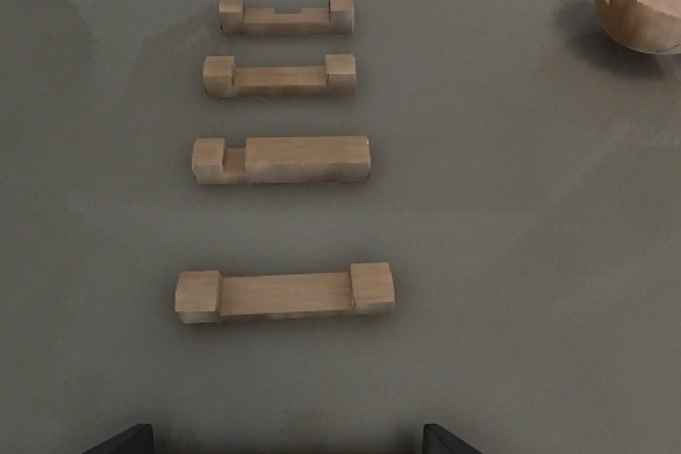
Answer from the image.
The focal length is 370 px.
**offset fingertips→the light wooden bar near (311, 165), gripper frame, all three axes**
Right 0.5 centimeters, then up 5.9 centimeters, then forward 5.2 centimeters.

